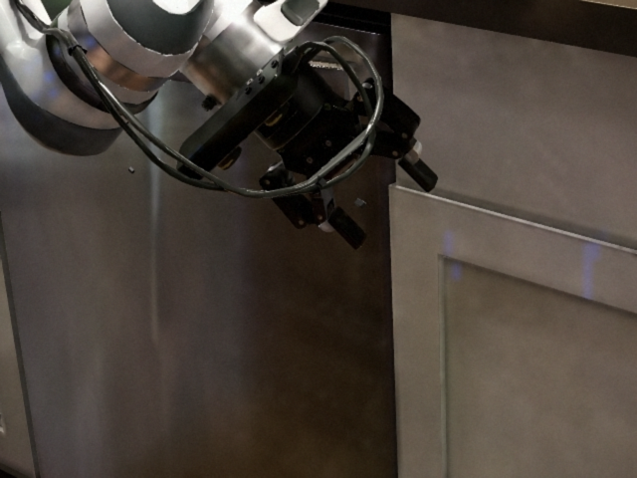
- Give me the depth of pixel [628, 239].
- ~1.2m.
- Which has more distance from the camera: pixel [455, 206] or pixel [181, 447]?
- Pixel [181, 447].
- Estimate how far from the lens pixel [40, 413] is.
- ~1.9m.
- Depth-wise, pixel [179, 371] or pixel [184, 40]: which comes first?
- Pixel [184, 40].
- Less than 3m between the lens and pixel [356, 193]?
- Yes.
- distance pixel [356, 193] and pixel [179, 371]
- ~0.4m.
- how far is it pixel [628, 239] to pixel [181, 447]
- ~0.7m.
